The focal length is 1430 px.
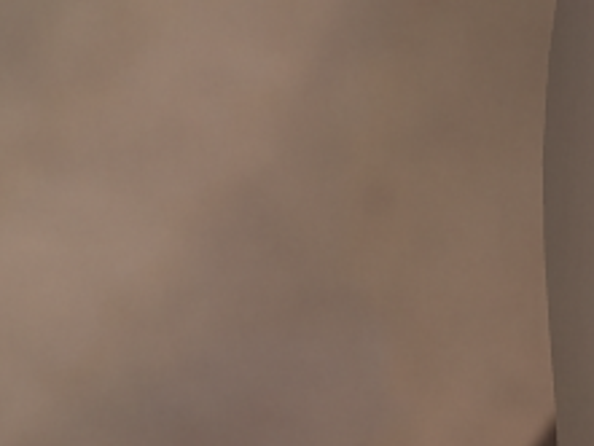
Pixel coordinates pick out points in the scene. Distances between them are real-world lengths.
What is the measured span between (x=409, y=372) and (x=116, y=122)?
1.04 inches

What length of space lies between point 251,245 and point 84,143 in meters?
0.013

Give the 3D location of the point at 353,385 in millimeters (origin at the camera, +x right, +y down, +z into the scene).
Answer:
(4, 11, 98)

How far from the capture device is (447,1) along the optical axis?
88 millimetres

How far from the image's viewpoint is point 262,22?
8.8 cm

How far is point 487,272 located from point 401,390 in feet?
0.035

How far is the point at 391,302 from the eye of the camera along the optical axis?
9.6 cm

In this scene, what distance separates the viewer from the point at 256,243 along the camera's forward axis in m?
0.094

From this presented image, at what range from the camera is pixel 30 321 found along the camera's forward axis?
0.095 meters

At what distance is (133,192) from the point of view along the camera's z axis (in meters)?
0.092

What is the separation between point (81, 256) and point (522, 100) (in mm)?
30

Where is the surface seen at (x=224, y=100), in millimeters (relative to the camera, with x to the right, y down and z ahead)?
(-5, -8, 90)

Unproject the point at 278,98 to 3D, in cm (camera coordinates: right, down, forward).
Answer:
(-0.1, -0.8, 9.0)

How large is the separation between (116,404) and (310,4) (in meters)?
0.031

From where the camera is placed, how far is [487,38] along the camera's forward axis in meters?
0.088

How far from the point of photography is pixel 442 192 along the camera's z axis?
0.092 metres

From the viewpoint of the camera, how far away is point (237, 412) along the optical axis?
0.325ft
